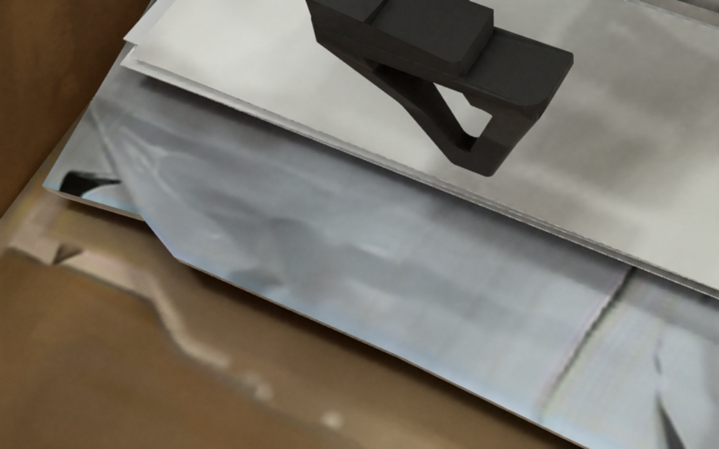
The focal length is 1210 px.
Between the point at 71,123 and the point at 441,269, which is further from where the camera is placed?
the point at 71,123

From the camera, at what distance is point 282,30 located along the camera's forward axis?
1.430 feet

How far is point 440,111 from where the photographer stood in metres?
0.353

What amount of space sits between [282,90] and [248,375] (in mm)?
99

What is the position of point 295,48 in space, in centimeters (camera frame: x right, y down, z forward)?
(-2.3, -6.3, 43.1)

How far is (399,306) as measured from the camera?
38.4cm

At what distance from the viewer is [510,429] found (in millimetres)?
379

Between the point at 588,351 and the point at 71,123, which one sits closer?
the point at 588,351

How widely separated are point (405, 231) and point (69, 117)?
0.496 ft

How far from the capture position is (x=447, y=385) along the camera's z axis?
1.280 feet

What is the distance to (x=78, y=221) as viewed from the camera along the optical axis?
445mm

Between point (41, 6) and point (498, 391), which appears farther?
point (41, 6)

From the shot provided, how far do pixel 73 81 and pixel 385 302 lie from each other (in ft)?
0.534

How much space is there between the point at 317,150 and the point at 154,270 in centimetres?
7.2

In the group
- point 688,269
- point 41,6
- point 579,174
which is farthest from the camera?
point 41,6

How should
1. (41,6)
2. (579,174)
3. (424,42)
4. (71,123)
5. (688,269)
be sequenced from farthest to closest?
(71,123)
(41,6)
(579,174)
(688,269)
(424,42)

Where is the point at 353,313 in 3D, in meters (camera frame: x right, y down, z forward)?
(-0.002, 0.028, 0.384)

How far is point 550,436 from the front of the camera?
377mm

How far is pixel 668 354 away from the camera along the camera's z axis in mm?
365

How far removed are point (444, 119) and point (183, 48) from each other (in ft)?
0.408

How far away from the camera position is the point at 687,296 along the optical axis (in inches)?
14.78

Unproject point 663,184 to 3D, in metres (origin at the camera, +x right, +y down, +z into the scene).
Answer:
(0.095, -0.013, 0.380)

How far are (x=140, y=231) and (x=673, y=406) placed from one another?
0.197m
